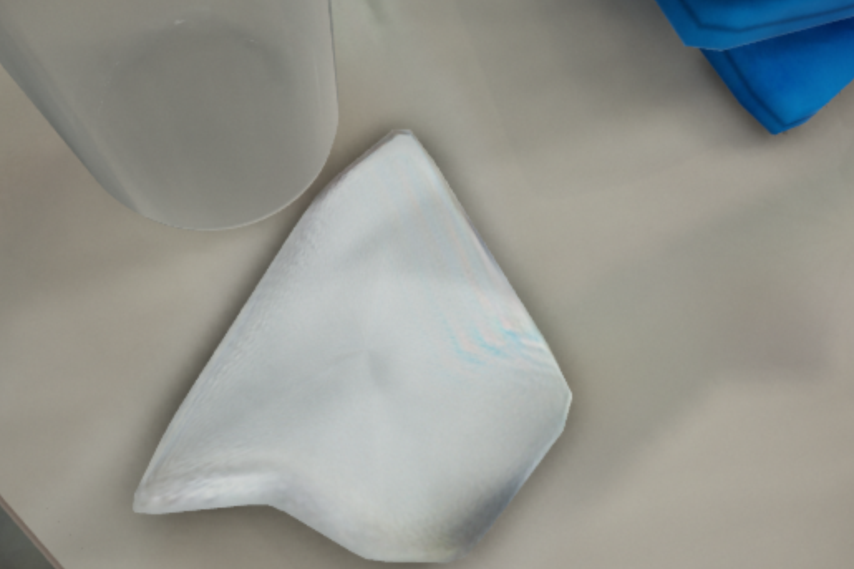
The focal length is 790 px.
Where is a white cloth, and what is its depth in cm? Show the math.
Position in the image: (375, 418)
Opposite edges: (245, 303), (523, 482)
Span in pixels = sqrt((523 - 245)**2 + (482 - 303)**2) = 331 px
Actual span ~ 10.0 cm
Depth = focal length * actual span / span in pixels = 790 * 10.0 / 331 = 23.9 cm
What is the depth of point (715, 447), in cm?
26.0
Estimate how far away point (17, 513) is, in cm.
23.1
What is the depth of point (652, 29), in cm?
29.9
